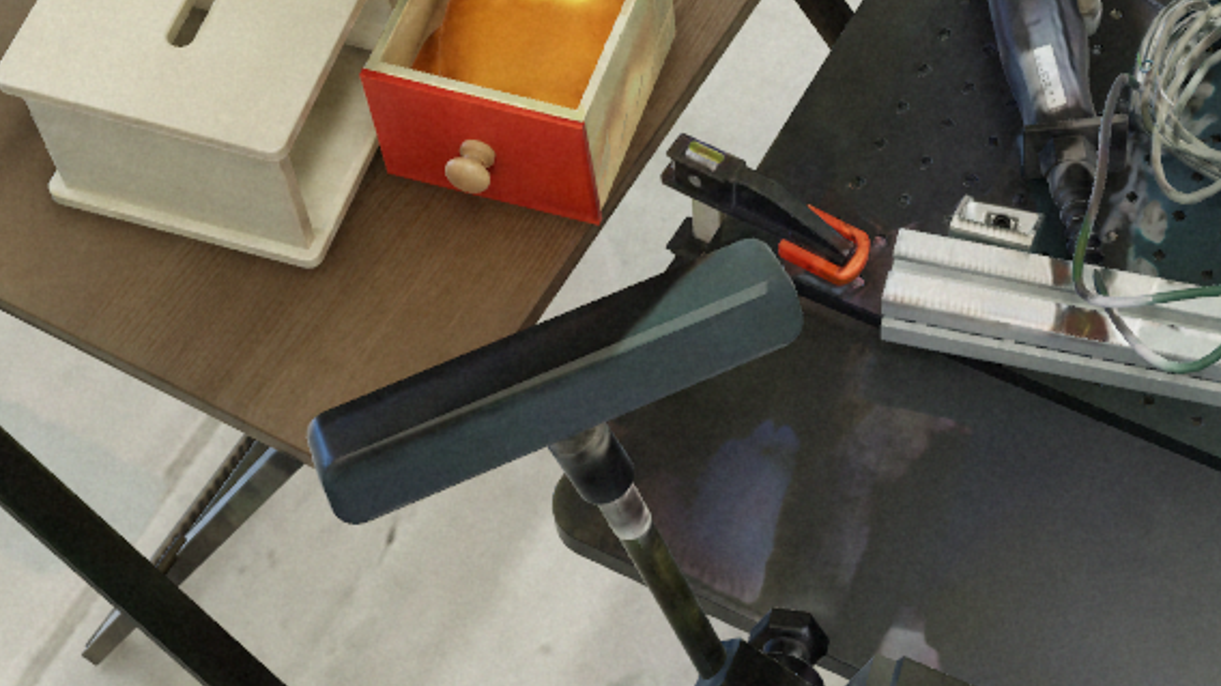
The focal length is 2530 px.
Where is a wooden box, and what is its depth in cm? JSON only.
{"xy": [209, 80], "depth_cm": 121.2}
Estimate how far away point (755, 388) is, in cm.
119.6
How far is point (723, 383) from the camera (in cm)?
119.7
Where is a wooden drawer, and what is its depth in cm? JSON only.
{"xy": [456, 121], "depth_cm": 125.3}
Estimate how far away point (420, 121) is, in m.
1.262
